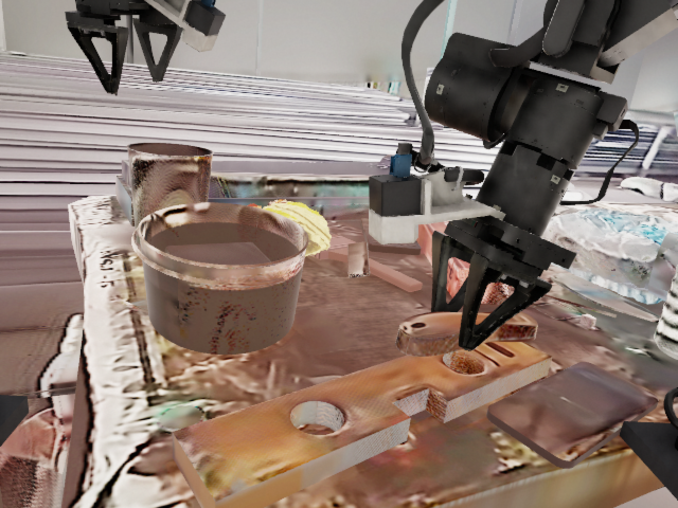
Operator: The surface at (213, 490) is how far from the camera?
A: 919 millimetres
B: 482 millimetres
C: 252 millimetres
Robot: C: 252 millimetres
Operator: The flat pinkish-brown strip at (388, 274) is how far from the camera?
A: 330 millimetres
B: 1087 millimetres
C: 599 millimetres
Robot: C: 599 millimetres
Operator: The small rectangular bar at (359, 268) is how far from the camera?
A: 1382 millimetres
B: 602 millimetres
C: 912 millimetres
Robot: B: 602 millimetres
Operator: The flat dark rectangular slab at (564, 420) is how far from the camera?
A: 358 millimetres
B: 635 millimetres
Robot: A: 358 millimetres
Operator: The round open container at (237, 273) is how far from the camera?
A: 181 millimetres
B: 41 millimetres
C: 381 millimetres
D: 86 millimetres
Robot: C: 381 millimetres
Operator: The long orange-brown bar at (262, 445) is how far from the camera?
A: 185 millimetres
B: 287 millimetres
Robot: B: 287 millimetres
